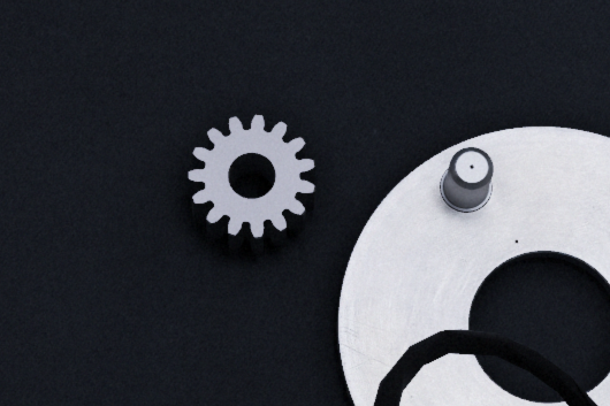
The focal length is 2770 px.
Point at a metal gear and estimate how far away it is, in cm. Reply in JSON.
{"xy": [294, 171], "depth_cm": 90.6}
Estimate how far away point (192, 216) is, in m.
0.928
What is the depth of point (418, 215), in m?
0.920
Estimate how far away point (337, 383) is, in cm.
91.5
